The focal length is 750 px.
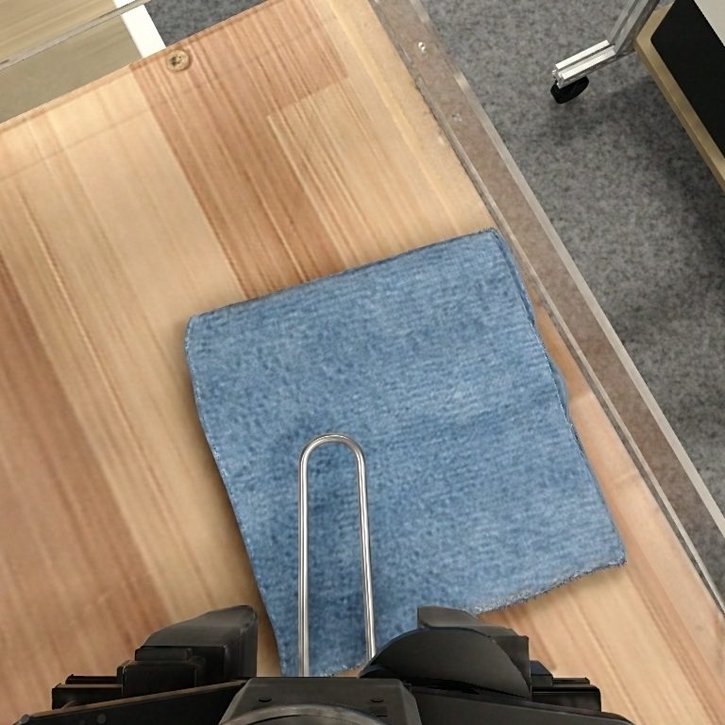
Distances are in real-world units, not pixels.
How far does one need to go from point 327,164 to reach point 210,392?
0.081 meters

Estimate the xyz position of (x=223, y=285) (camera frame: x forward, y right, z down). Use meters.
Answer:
(0.229, -0.042, -0.023)

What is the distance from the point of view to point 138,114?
0.779 ft

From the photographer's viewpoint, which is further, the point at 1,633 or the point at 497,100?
the point at 497,100

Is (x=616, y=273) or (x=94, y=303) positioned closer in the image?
(x=94, y=303)

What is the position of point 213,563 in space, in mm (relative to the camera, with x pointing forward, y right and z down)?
(216, -43, 58)

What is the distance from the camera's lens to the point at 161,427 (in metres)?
0.222

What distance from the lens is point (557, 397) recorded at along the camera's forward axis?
0.217 metres

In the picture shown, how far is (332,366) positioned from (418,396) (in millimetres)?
26

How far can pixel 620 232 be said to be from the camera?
0.860 metres

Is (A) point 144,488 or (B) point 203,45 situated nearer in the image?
(A) point 144,488

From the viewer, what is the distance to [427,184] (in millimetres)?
235

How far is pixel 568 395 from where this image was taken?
0.737 feet

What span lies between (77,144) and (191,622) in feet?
0.504

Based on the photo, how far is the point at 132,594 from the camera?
214 millimetres

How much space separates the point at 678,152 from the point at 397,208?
0.762 m

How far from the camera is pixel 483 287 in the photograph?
8.61 inches
